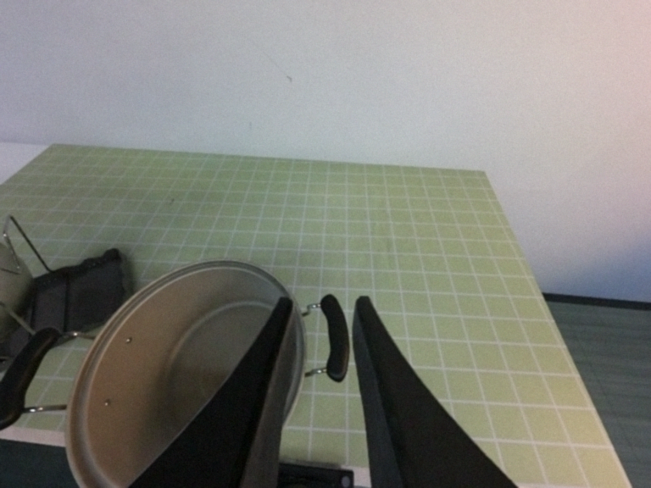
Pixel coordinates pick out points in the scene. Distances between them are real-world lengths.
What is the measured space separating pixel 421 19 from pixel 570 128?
1.314ft

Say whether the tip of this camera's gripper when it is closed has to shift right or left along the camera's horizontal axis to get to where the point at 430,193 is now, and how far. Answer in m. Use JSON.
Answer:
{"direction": "right", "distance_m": 0.251}

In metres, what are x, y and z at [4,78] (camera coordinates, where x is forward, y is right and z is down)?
(0.509, -0.730, -0.377)

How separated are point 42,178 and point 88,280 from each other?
0.400 meters

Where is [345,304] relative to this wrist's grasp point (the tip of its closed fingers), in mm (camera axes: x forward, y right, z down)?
(289, 35, 76)

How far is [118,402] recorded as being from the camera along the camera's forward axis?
0.795ft

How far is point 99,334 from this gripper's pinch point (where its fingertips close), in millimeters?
286

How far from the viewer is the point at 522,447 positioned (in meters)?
0.284

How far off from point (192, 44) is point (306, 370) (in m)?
0.613

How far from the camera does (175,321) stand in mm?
326

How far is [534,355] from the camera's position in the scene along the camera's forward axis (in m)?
0.342

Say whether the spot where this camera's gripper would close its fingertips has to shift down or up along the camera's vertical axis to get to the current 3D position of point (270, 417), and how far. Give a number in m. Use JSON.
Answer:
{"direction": "down", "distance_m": 0.018}

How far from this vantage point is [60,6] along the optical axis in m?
0.396

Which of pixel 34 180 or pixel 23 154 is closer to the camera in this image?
pixel 34 180

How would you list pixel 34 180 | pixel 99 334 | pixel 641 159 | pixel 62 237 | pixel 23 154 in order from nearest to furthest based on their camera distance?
pixel 99 334, pixel 62 237, pixel 641 159, pixel 34 180, pixel 23 154

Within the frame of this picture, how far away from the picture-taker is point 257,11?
375mm

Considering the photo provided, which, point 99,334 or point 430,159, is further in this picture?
point 430,159

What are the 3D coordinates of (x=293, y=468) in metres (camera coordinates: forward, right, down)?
(0.261, -0.037, 0.262)

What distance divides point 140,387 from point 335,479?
25.8 centimetres

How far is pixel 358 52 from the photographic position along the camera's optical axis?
0.407m

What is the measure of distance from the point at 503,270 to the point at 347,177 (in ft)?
1.259

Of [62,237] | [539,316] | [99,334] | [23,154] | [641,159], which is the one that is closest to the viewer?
[99,334]

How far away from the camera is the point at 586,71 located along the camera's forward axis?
1.301ft

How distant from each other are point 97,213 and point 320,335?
1.861 ft

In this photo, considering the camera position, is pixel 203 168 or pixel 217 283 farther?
pixel 203 168

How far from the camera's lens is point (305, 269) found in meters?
0.423

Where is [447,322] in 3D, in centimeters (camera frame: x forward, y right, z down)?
(37.0, 20.2, 13.0)
